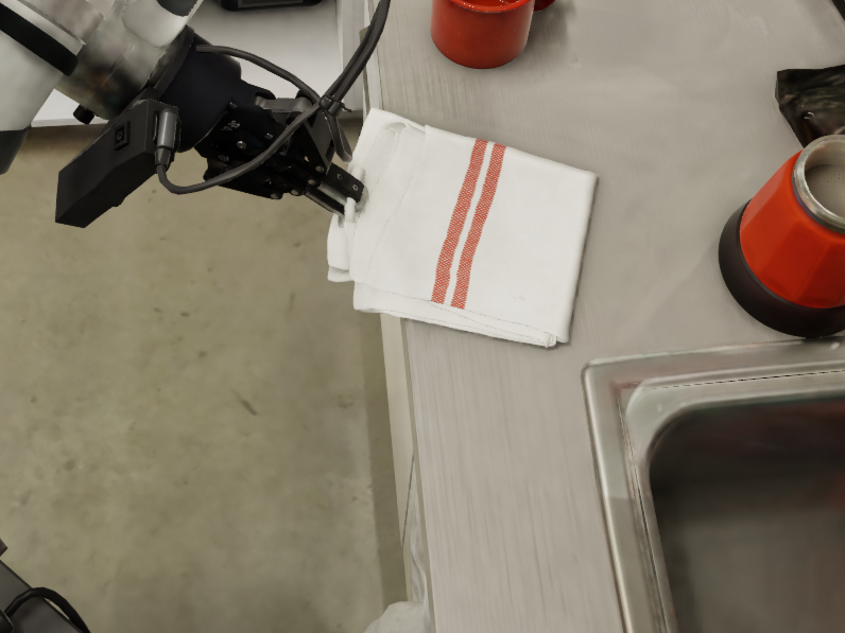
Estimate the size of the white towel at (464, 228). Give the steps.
Actual size ≈ 17.4 cm
Endpoints: (345, 205), (582, 251)
Apparent size = √((582 − 345)² + (251 − 205)²) = 241 px
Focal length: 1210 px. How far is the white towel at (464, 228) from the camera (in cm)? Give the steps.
Depth = focal length × actual size / apparent size = 1210 × 17.4 / 241 = 87.4 cm
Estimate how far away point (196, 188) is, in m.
0.664
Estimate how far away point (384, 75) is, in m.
0.951
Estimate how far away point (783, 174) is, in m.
0.812
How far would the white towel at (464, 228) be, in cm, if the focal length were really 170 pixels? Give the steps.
Depth = focal length × actual size / apparent size = 170 × 17.4 / 241 = 12.3 cm
